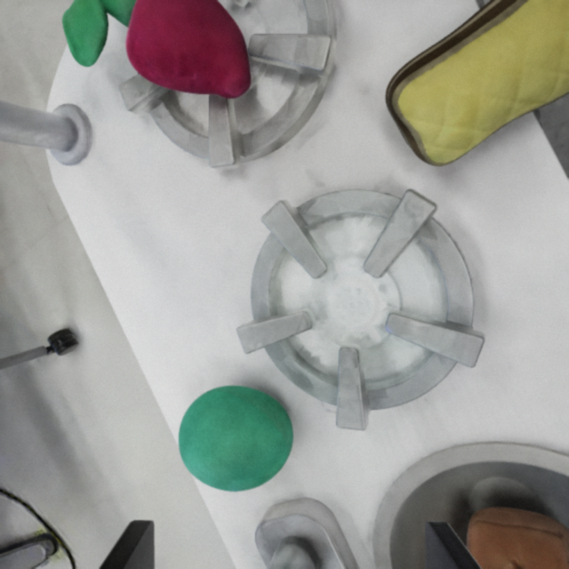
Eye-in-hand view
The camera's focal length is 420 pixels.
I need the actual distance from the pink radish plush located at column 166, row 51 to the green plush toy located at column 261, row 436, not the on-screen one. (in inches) Roughly 8.2 inches.
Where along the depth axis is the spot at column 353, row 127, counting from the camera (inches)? Roughly 9.5 inches.
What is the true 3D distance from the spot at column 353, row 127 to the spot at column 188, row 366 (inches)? Roughly 7.8 inches.
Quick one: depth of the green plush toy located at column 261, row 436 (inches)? Roughly 9.4 inches.
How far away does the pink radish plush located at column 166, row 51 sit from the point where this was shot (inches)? Roughly 8.0 inches.
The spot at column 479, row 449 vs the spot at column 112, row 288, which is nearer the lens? The spot at column 479, row 449.
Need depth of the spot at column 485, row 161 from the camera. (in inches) Roughly 8.6 inches.
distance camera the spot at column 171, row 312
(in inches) Roughly 12.1 inches.
